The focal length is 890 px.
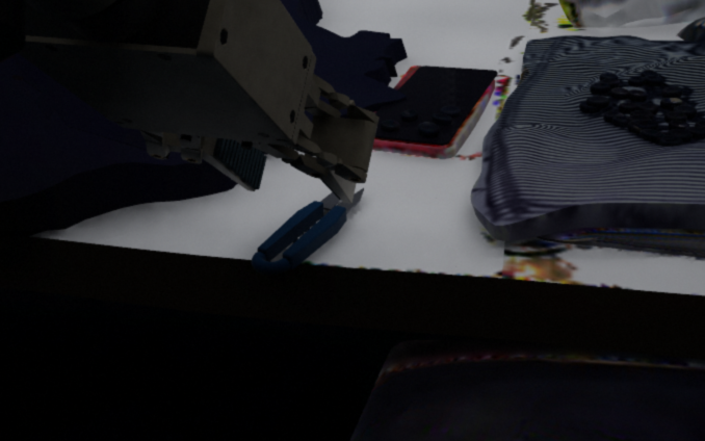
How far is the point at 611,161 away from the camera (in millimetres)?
539

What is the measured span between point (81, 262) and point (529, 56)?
41.2 centimetres

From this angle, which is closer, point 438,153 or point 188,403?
point 438,153

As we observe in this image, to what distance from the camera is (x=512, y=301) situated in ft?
1.52

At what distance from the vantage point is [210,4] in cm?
28.2

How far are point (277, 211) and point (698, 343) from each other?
9.65 inches

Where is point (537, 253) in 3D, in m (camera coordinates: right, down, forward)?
(0.099, 0.018, 0.476)

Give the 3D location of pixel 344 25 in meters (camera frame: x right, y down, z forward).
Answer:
(-0.008, -0.190, 0.864)

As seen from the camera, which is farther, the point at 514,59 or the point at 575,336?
the point at 514,59

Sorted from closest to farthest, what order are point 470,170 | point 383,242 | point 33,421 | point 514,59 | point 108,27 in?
point 108,27
point 383,242
point 470,170
point 514,59
point 33,421

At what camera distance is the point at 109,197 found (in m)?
0.53

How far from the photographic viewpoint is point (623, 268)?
1.507 ft

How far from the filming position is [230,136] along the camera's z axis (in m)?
0.35

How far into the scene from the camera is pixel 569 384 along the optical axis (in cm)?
44.9

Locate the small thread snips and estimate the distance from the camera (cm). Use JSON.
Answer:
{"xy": [293, 256], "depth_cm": 46.9}

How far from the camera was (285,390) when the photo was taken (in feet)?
5.23

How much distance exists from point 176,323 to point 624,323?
143.3 centimetres

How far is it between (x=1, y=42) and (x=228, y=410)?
4.887 ft
